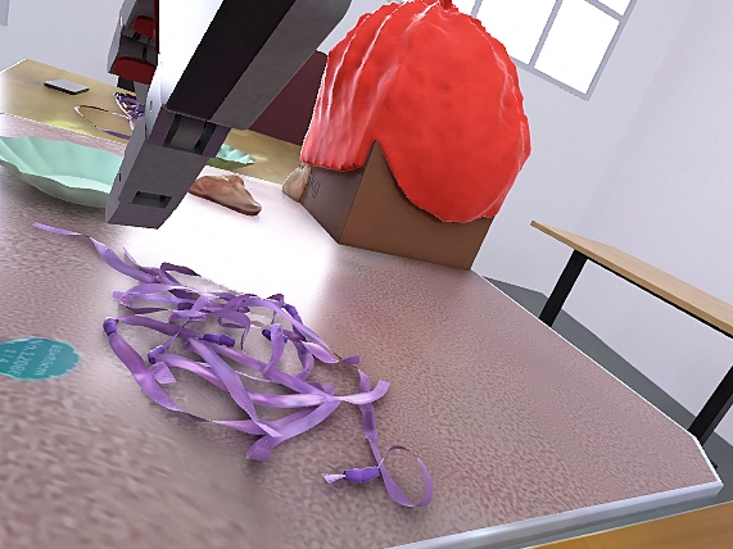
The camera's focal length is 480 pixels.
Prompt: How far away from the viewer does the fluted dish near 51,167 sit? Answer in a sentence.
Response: The estimated depth of the fluted dish near 51,167 from the camera is 62.2 cm.

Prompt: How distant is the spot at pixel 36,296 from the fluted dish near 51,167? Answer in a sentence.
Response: The straight-line distance between the fluted dish near 51,167 and the spot at pixel 36,296 is 31.9 cm.

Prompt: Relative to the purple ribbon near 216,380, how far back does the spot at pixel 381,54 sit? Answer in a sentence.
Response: Along the optical axis, the spot at pixel 381,54 is offset behind the purple ribbon near 216,380 by 40.0 cm.

